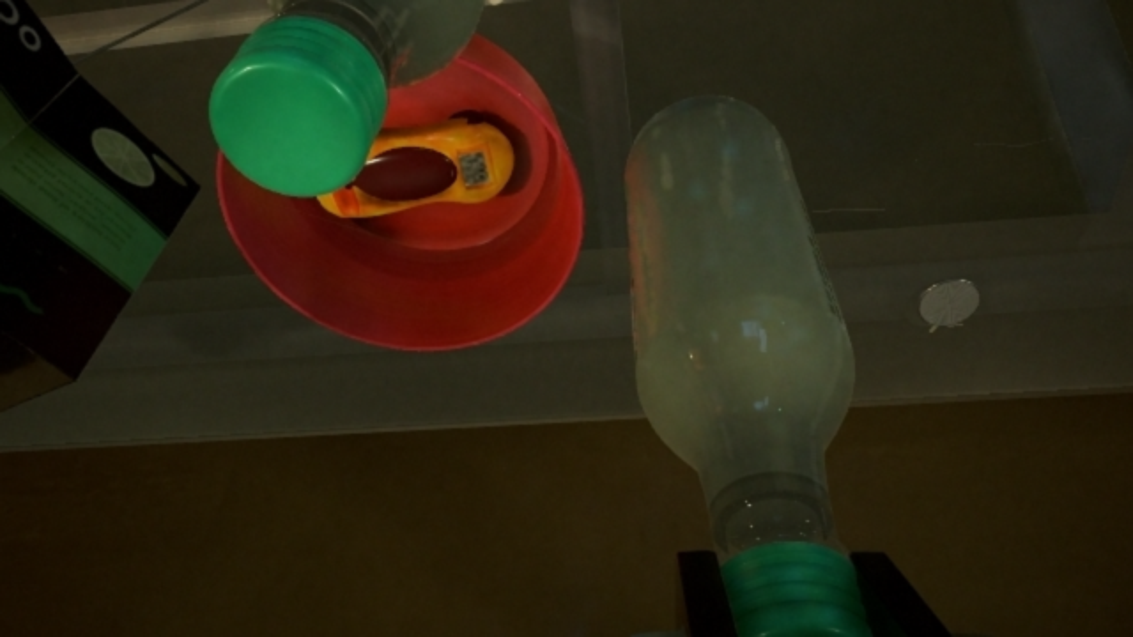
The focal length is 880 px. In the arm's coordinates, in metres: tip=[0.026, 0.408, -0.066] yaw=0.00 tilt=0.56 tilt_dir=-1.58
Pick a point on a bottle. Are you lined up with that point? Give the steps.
Bottle: pixel (749, 280)
Going straight down, the gripper lands at: (770, 544)
Gap right in the image ≈ -0.002 m
Gap up in the image ≈ 0.029 m
Image right, in the arm's axes = (cos(yaw), sin(yaw)) = (cos(0.00), sin(0.00)) = (1.000, 0.000)
Image up, in the arm's axes = (-sin(yaw), cos(yaw)) = (0.000, 1.000)
Move = gap right · image right + gap up · image up = -0.002 · (1.000, 0.000) + 0.029 · (0.000, 1.000) = (-0.002, 0.029) m
Target = tip + move = (0.026, 0.408) + (-0.002, 0.029) = (0.024, 0.437) m
Distance to move = √((-0.002)² + 0.029²) = 0.029 m
Lined up (within 0.02 m)? 0.029 ≥ 0.02, so no
